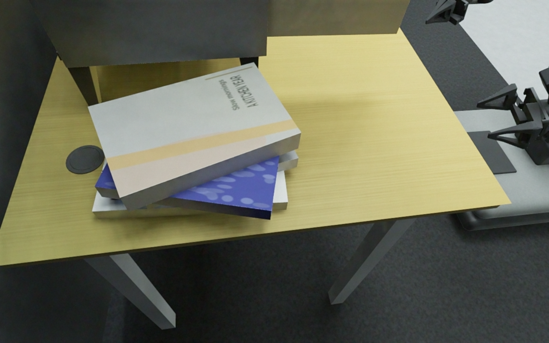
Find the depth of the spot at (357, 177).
50.8 cm
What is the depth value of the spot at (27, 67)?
66.5 cm
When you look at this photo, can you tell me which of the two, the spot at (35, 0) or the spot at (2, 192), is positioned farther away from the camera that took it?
The spot at (2, 192)
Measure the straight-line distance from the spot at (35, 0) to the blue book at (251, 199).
34.4 cm
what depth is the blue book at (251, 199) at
39.9 cm
